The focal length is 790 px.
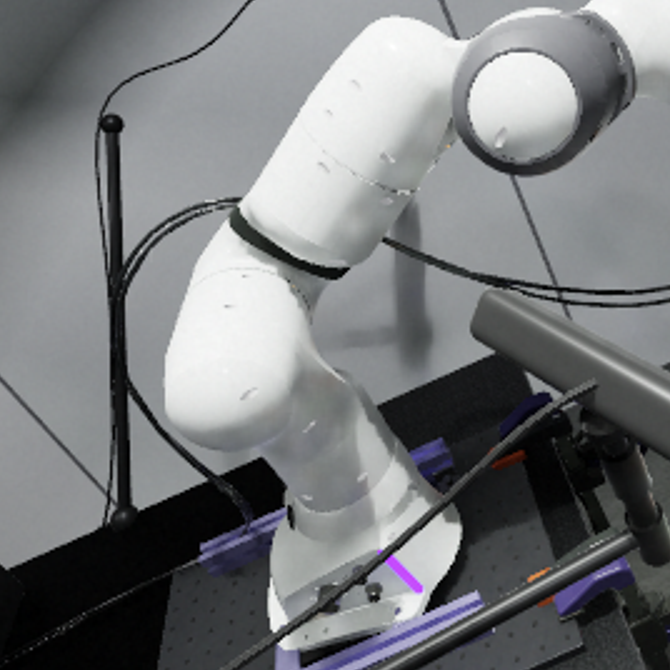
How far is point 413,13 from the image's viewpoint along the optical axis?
1.48 metres

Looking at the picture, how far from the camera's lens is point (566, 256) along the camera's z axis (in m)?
1.81

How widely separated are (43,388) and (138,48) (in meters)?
0.83

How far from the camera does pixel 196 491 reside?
1215mm

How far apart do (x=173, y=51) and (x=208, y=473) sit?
93.9 cm

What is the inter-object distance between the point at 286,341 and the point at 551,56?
307 millimetres

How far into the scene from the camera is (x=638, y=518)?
391mm

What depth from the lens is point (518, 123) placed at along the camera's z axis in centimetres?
46.2

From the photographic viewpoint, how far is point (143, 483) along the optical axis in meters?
2.14

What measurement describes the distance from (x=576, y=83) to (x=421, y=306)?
4.695ft

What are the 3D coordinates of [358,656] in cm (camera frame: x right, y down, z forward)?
(3.3, 30.3, 82.7)

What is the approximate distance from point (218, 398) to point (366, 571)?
257mm

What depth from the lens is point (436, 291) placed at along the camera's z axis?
1.85 metres

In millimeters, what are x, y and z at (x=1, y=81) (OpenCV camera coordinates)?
(-604, -483, 1549)

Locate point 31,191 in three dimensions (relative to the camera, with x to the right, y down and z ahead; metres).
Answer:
(-0.584, -0.300, 1.679)

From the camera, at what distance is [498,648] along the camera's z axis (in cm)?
78.6

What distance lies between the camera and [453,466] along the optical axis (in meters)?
0.97
